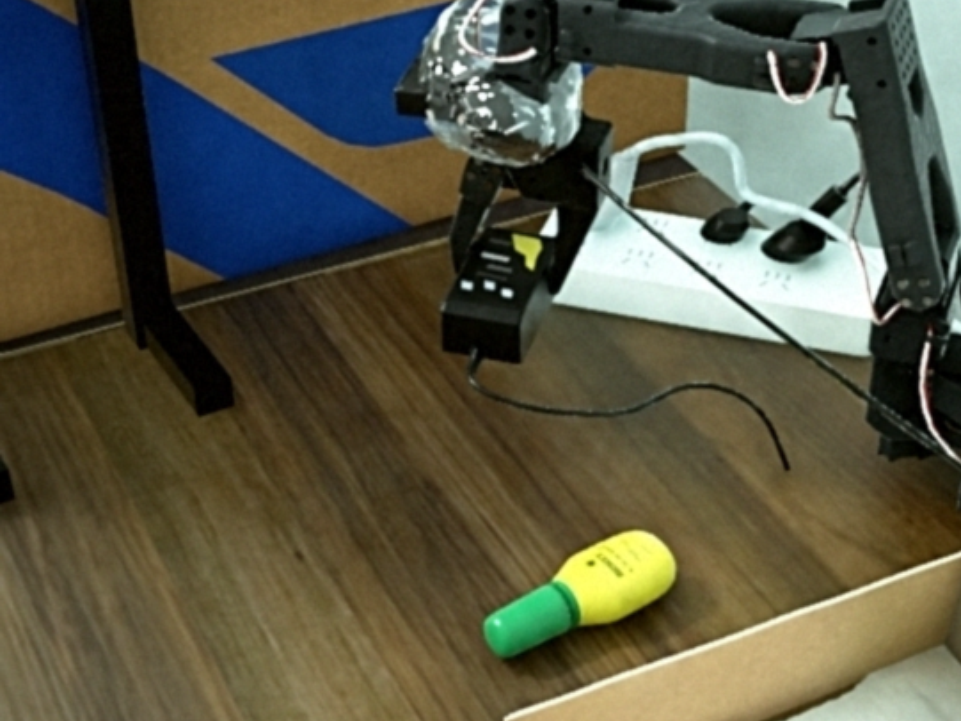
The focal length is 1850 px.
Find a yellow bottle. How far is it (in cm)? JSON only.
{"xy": [583, 588], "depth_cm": 86.0}
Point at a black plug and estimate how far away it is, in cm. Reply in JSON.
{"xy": [730, 222], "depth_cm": 109.3}
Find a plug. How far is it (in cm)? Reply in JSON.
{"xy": [803, 245], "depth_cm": 107.4}
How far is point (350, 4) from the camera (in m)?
1.056
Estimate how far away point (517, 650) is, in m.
0.846
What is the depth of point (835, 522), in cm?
93.8
